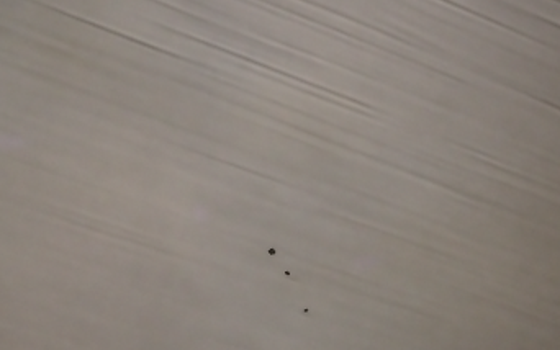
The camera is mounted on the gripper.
1. How far is the surface at (521,314) located from the surface at (266,187)?
A) 0.102 meters B) 0.457 meters C) 0.966 meters D) 0.216 meters
A)
2. Can you tell how far the surface at (395,183) is from the camera?
A) 0.589 meters B) 0.326 meters C) 0.180 meters
B)
3. Compute the depth of the surface at (243,331) in camera coordinates.
A) 0.240 meters B) 0.345 meters
B)
4. How far into the scene is the surface at (521,314), counting from the camera?
A) 0.358 meters B) 0.782 meters
A)
5. If I'm looking through this camera, how far away is the surface at (338,185)?
A) 0.682 meters B) 0.323 meters C) 0.469 meters
B)
6. Camera distance of the surface at (547,309)?
A) 0.232 meters B) 0.359 meters
B)
7. Range to the surface at (38,332)?
A) 0.226 meters B) 0.334 meters C) 0.494 meters
B)
8. camera to the surface at (266,187) distance pls
A) 0.058 meters B) 0.320 meters C) 0.103 meters D) 0.181 meters
B)
